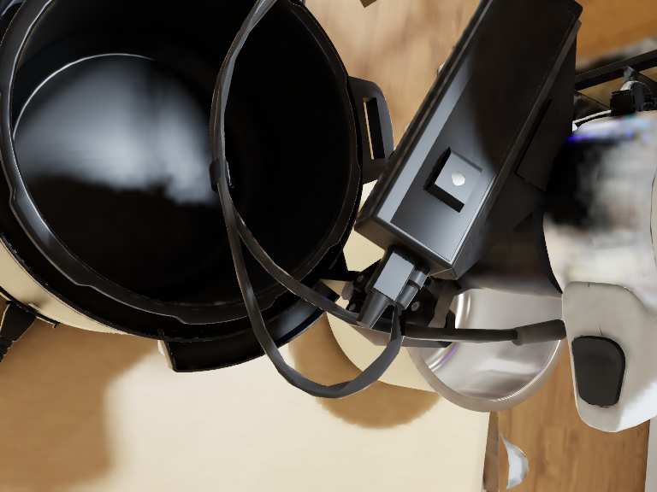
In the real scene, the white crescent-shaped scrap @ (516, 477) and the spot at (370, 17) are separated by 117.5 cm, point to point.
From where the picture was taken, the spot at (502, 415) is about 193.4 cm away.
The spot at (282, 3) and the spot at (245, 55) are 8.7 cm apart.
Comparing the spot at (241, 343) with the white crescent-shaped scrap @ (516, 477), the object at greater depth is the white crescent-shaped scrap @ (516, 477).
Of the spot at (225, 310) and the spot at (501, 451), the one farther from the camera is the spot at (501, 451).
